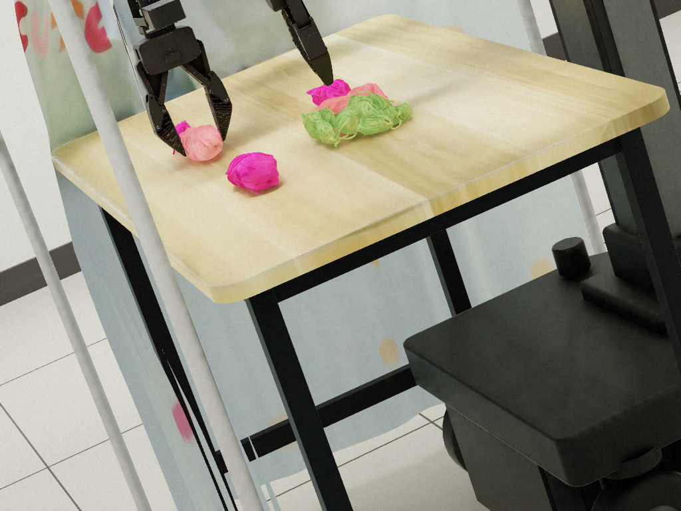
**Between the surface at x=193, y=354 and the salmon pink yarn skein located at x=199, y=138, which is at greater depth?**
The salmon pink yarn skein located at x=199, y=138, it's more distant.

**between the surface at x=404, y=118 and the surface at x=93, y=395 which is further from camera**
The surface at x=93, y=395 is farther.

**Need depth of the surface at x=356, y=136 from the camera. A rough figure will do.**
About 9 feet.

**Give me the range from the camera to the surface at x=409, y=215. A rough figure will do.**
I'd estimate 8 feet.

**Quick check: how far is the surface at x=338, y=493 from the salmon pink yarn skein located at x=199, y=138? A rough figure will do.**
Estimated: 2 feet.

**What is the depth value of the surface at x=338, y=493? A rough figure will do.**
Somewhere near 8 feet.

